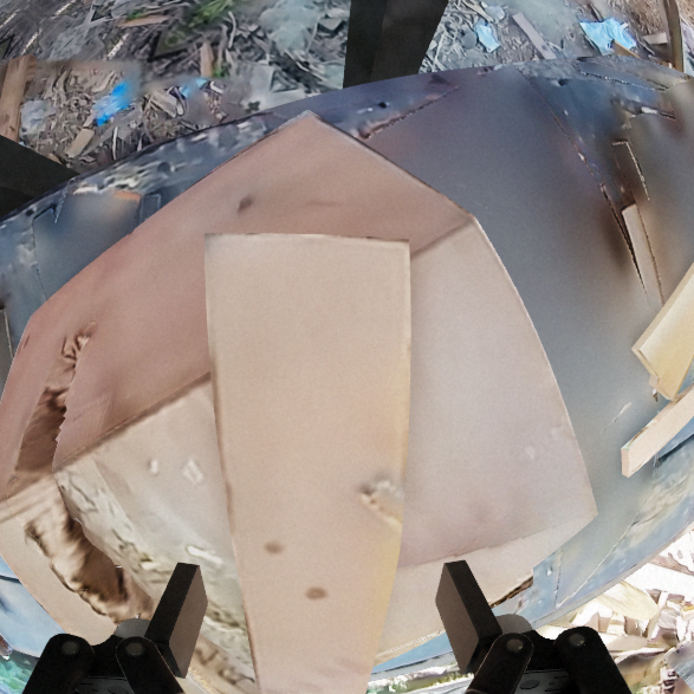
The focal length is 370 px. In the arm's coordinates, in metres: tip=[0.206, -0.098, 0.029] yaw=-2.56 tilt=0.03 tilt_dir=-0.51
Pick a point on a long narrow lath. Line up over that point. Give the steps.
Long narrow lath: at (631, 455)
Spot straight below the gripper: (322, 562)
Error right in the image ≈ 0.338 m
Error up in the image ≈ -0.062 m (measured in the arm's xy plane; from this camera angle, the point appears above the landing spot)
Image right, in the arm's axes = (cos(yaw), sin(yaw)) = (cos(-2.56), sin(-2.56)) = (-0.836, -0.549)
Image up, in the arm's axes = (-sin(yaw), cos(yaw)) = (0.549, -0.836)
Move = error right · image right + error up · image up = 0.338 · (-0.836, -0.549) + (-0.062) · (0.549, -0.836) = (-0.317, -0.134) m
Target = tip + move = (0.206, -0.098) + (-0.317, -0.134) = (-0.111, -0.232) m
Length of the move = √((-0.317)² + (-0.134)²) = 0.344 m
Lined up already (within 0.02 m)? 0.344 ≥ 0.02, so no
